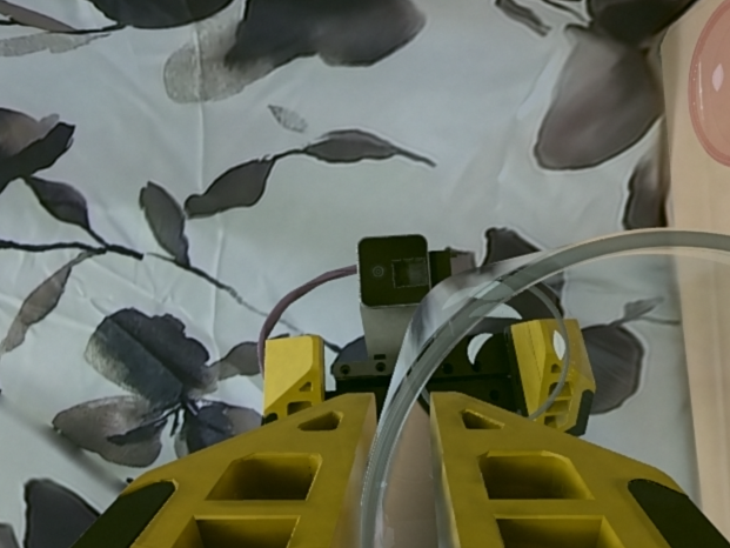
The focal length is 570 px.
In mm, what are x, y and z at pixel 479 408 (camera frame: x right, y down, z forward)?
(17, 19, 84)

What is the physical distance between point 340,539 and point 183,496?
0.059ft

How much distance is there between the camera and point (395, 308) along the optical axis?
351mm

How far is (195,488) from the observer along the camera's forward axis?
67 mm

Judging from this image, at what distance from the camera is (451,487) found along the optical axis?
6.4 cm

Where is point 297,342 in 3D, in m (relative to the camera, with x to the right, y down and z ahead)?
(-0.028, 0.029, 0.248)

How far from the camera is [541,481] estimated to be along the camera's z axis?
7.4 centimetres

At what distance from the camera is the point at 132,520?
0.062m

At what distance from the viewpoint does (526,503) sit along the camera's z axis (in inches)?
2.40

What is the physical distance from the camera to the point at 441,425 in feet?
0.261

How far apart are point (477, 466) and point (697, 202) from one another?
0.493 m

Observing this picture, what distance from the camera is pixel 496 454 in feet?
0.235

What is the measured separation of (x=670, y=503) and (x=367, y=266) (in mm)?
271

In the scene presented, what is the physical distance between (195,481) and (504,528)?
0.035 meters

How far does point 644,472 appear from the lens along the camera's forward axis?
0.066 m

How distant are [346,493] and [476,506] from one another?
0.048ft

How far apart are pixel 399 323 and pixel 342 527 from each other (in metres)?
0.286

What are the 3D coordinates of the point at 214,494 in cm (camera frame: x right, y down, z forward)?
(-1.7, 2.5, 6.7)
